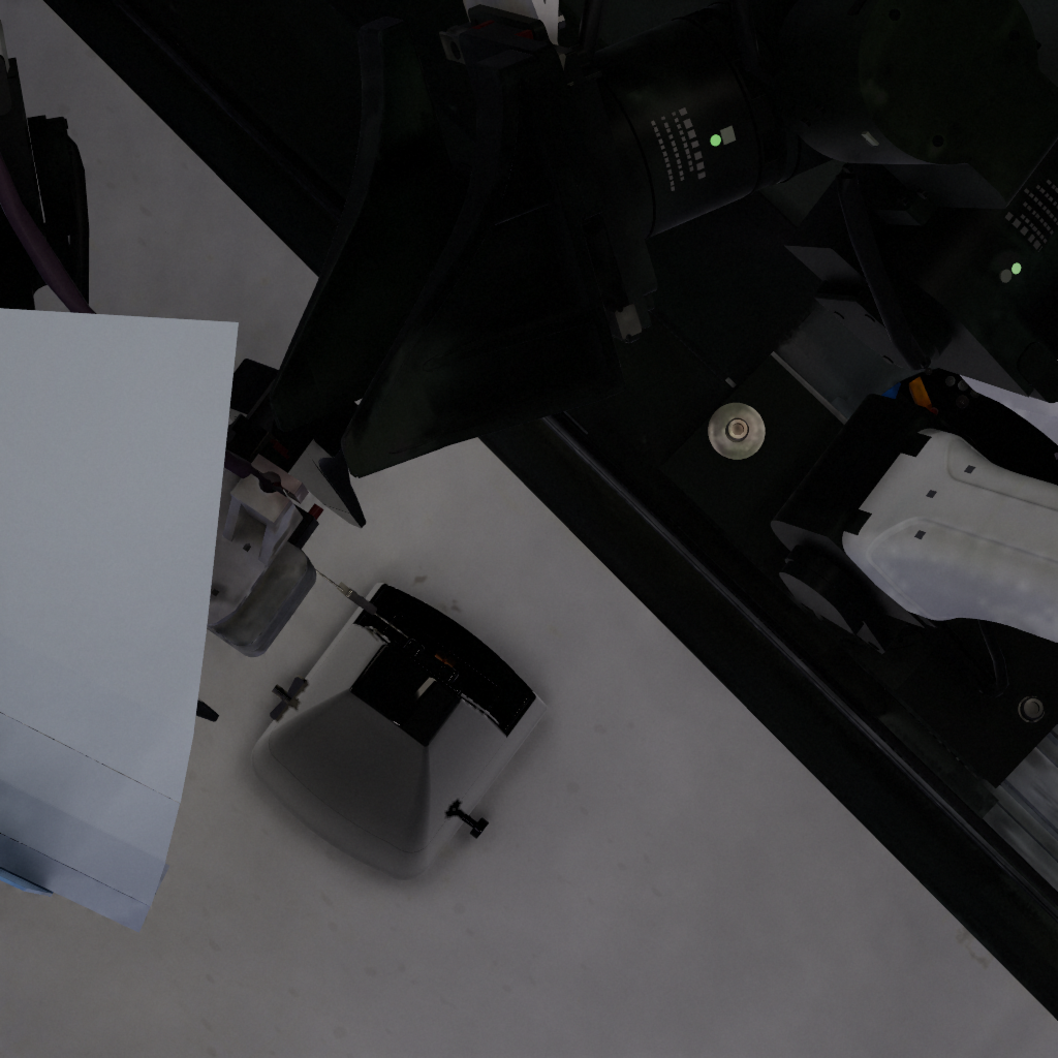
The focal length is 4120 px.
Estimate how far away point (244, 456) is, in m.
1.500
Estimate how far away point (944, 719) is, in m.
1.775
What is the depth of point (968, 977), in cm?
178.1
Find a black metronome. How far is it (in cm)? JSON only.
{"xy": [418, 735], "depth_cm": 158.1}
